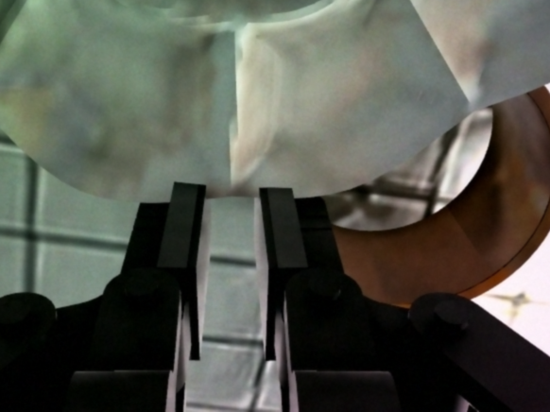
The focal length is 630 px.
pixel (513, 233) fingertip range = 10 centimetres
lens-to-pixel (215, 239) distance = 24 centimetres
